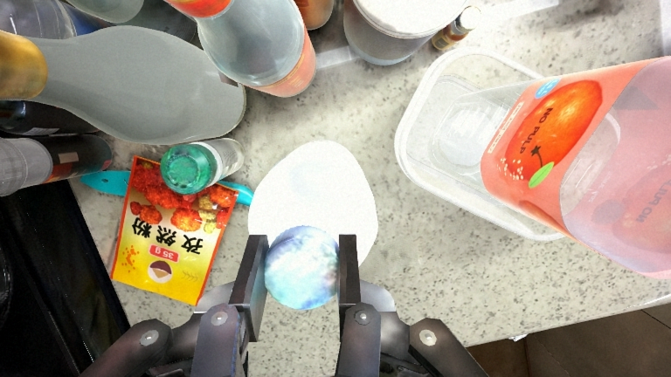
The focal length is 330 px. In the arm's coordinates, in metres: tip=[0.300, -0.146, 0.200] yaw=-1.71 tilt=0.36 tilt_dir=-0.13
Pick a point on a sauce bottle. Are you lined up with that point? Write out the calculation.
Sauce bottle: at (285, 58)
Spot straight below the gripper: (323, 168)
Error right in the picture ~ -0.018 m
Error up in the picture ~ 0.093 m
Picture right, in the arm's axes = (cos(yaw), sin(yaw)) = (cos(-1.71), sin(-1.71)) = (-0.139, -0.990)
Picture up, in the arm's axes = (-sin(yaw), cos(yaw)) = (0.990, -0.139)
Move = error right * picture right + error up * picture up = -0.018 * (-0.139, -0.990) + 0.093 * (0.990, -0.139) = (0.095, 0.005) m
New position = tip + move = (0.300, -0.146) + (0.095, 0.005) = (0.395, -0.141) m
Distance to move = sqrt(0.095**2 + 0.005**2) = 0.095 m
Lined up (within 0.02 m)? 0.095 >= 0.02, so no
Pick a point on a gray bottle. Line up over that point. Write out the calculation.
Gray bottle: at (128, 68)
Spot straight below the gripper: (323, 168)
Error right in the picture ~ -0.104 m
Error up in the picture ~ 0.084 m
Picture right, in the arm's axes = (cos(yaw), sin(yaw)) = (cos(-1.71), sin(-1.71)) = (-0.139, -0.990)
Picture up, in the arm's axes = (-sin(yaw), cos(yaw)) = (0.990, -0.139)
Move = error right * picture right + error up * picture up = -0.104 * (-0.139, -0.990) + 0.084 * (0.990, -0.139) = (0.098, 0.091) m
New position = tip + move = (0.300, -0.146) + (0.098, 0.091) = (0.398, -0.055) m
Distance to move = sqrt(0.098**2 + 0.091**2) = 0.134 m
Already lined up (within 0.02 m)? 0.134 >= 0.02, so no
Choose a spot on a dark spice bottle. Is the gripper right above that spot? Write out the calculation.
Dark spice bottle: at (77, 160)
Spot straight below the gripper: (323, 168)
Error right in the picture ~ -0.236 m
Error up in the picture ~ 0.016 m
Picture right, in the arm's axes = (cos(yaw), sin(yaw)) = (cos(-1.71), sin(-1.71)) = (-0.139, -0.990)
Picture up, in the arm's axes = (-sin(yaw), cos(yaw)) = (0.990, -0.139)
Move = error right * picture right + error up * picture up = -0.236 * (-0.139, -0.990) + 0.016 * (0.990, -0.139) = (0.049, 0.231) m
New position = tip + move = (0.300, -0.146) + (0.049, 0.231) = (0.349, 0.085) m
Distance to move = sqrt(0.049**2 + 0.231**2) = 0.236 m
Lined up (within 0.02 m)? 0.236 >= 0.02, so no
